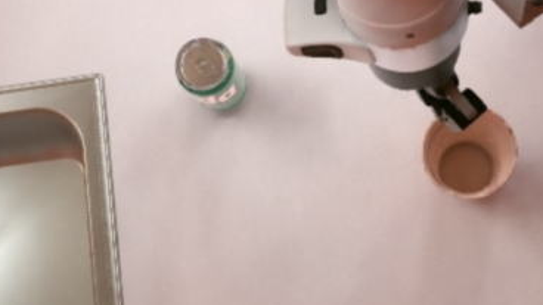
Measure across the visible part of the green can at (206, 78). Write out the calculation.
True span: about 5.3 cm
Edge pixels: (191, 94), (231, 54)
Span in the image = sqrt((231 - 191)^2 + (94 - 54)^2) = 57 px
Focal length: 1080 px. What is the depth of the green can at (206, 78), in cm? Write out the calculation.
Depth = focal length * true span / span in the image = 1080 * 5.3 / 57 = 100.4 cm
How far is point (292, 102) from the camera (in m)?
1.108
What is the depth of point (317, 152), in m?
1.097
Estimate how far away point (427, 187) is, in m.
1.088
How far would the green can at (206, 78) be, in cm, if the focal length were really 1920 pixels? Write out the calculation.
Depth = focal length * true span / span in the image = 1920 * 5.3 / 57 = 178.5 cm
